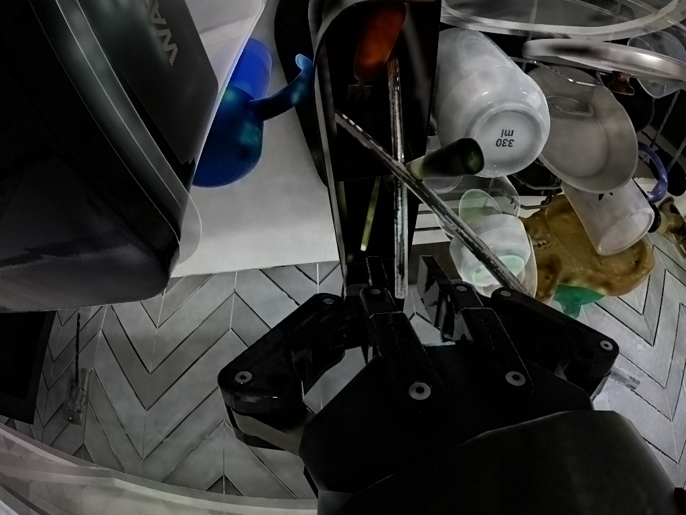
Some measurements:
What depth would a depth sensor at the camera report for the straight silver rod at pixel x=399, y=271 in millimetres?
182

What's the camera's distance to the surface at x=91, y=457 in millimetres?
364

Estimate how far from the lens the surface at x=129, y=357 is. [millimetres]
470

